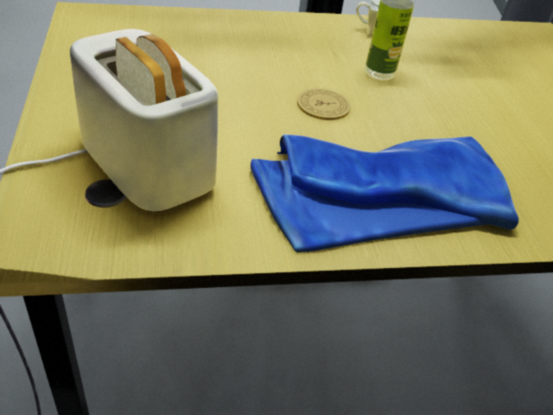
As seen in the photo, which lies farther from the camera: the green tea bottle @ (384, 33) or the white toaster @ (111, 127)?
Between the green tea bottle @ (384, 33) and the white toaster @ (111, 127), the greater distance from the camera belongs to the green tea bottle.
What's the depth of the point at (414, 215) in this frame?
The photo places the point at (414, 215) at a depth of 83 cm.
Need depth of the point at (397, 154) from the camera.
The range from the camera to the point at (397, 154) is 88 cm.
